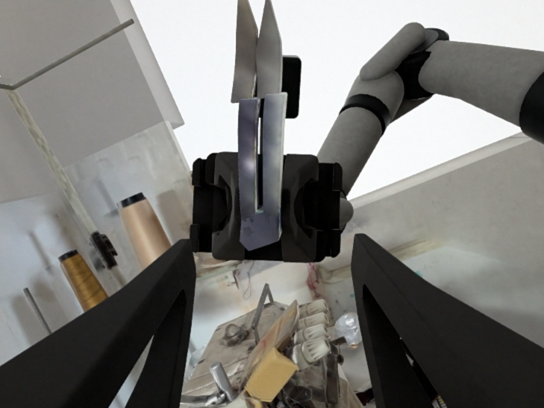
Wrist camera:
### distance from the beige thread cone at (134, 213) to the thread stand at (105, 253)? [centimeters]
12cm

### Measure how far the gold thread cone at (72, 270) and the point at (323, 198) are from each other. [centimeters]
54cm

### What's the extra depth of the gold thread cone at (72, 270) beyond the thread snips at (264, 57)? [centimeters]
50cm

### How far is the point at (131, 349) to the thread snips at (264, 57)? [centimeters]
11cm

### Relative to the camera, is the point at (131, 349) nearer than the thread stand at (105, 253)?
yes

### Determine whether the beige thread cone at (134, 213) is positioned at a distance of less than 200cm from the camera.
yes

### Are the camera and the point at (146, 376) separated by more than 20cm?
no

### From the camera's viewpoint, is the point at (295, 101) closer in than the point at (384, 291)?
no

